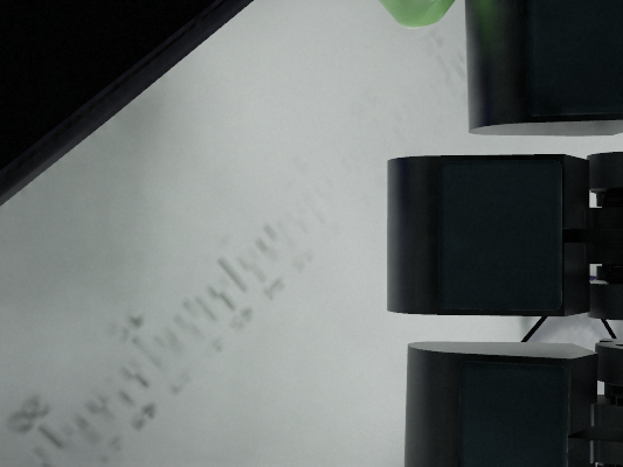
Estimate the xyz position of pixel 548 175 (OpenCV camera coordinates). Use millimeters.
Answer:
(35, -8, 106)

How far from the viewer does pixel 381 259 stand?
7.25 inches

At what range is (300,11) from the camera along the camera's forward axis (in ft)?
0.552

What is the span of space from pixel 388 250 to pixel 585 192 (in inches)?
1.27

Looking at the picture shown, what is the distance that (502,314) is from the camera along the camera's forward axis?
0.356ft

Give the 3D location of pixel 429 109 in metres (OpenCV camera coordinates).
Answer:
(0.030, -0.032, 0.187)

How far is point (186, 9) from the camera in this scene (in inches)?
20.49

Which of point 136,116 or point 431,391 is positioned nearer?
point 431,391

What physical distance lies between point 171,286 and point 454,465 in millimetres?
77

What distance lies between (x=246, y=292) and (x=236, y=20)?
6.1 centimetres

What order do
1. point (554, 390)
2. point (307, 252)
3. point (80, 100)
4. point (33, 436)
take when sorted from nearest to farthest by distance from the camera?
1. point (554, 390)
2. point (33, 436)
3. point (307, 252)
4. point (80, 100)

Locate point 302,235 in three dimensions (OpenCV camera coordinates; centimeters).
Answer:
(-0.2, 0.0, 17.3)

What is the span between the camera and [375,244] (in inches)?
7.20

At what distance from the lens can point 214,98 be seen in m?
0.161

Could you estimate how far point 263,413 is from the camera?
0.173 m

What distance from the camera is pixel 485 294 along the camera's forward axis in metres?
0.107

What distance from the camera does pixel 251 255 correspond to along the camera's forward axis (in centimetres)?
16.8

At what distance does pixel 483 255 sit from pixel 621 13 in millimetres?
44

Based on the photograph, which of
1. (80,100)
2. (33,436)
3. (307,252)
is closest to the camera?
(33,436)

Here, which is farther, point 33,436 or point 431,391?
point 33,436

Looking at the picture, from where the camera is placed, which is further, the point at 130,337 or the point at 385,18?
the point at 385,18

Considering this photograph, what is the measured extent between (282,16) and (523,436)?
0.351 feet
